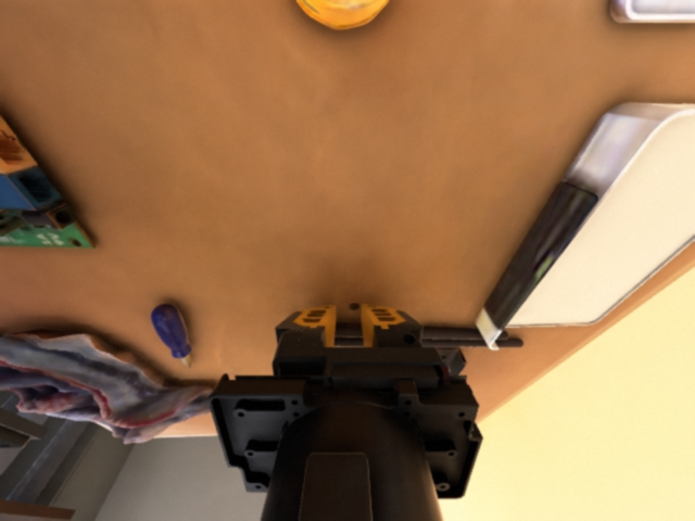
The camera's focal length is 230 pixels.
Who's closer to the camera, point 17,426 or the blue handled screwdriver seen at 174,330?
The blue handled screwdriver seen at 174,330

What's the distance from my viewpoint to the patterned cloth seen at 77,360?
About 19.4 cm

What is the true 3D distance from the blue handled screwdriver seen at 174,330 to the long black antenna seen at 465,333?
About 24.0 cm

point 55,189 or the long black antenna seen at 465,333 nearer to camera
Point 55,189

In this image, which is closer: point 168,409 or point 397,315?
Point 397,315

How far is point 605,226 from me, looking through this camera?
About 14.8 cm

